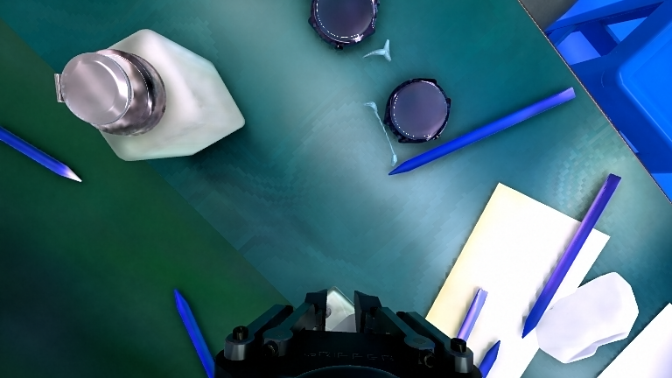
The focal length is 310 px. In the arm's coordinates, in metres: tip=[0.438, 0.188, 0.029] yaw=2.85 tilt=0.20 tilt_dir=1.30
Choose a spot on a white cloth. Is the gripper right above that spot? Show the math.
White cloth: at (591, 324)
Going straight down, the gripper lands at: (340, 269)
Offset right in the image ≈ 0.211 m
Offset up in the image ≈ -0.029 m
Image right, in the arm's axes = (cos(yaw), sin(yaw)) = (cos(2.85), sin(2.85)) = (-0.958, 0.287)
Image up, in the arm's axes = (-sin(yaw), cos(yaw)) = (-0.287, -0.958)
Move = offset right × image right + offset up × image up = 0.211 × (-0.958, 0.287) + (-0.029) × (-0.287, -0.958) = (-0.194, 0.088) m
Target = tip + move = (0.438, 0.188) + (-0.194, 0.088) = (0.244, 0.276) m
Length of the move = √((-0.194)² + 0.088²) = 0.213 m
Lined up (within 0.02 m)? 0.213 ≥ 0.02, so no
